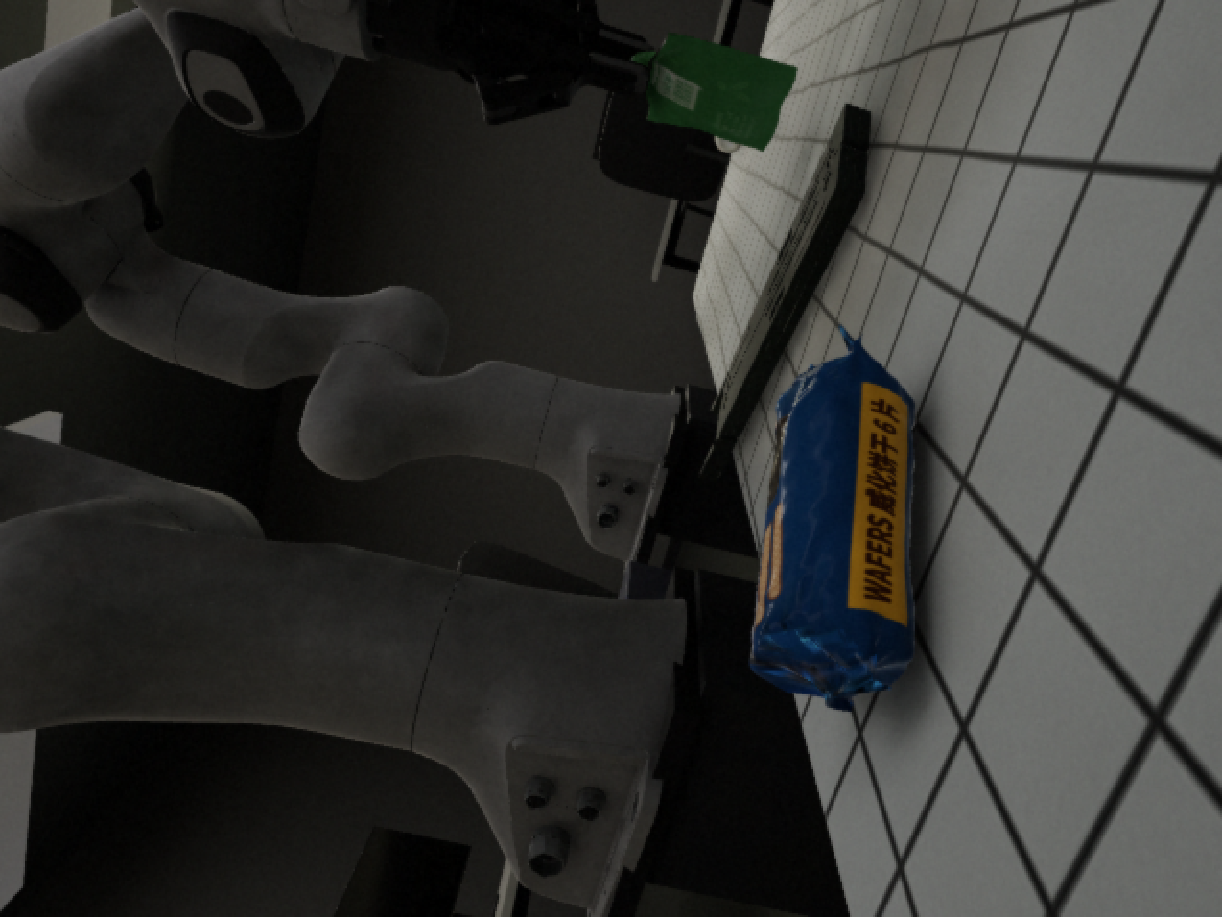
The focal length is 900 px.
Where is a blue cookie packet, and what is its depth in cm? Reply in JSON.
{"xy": [812, 641], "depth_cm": 20.9}
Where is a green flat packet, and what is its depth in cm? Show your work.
Location: (708, 91)
Endpoints: (648, 72), (780, 108)
Size in pixels = √((780 - 648)² + (108 - 72)²) = 137 px
Real size ≈ 9.2 cm
Depth = focal length · real size / size in pixels = 900 · 9.2 / 137 = 60.4 cm
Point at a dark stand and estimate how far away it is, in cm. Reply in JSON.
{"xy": [797, 282], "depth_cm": 44.5}
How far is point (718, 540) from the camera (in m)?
1.01
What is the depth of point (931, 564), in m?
0.22
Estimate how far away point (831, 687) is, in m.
0.21
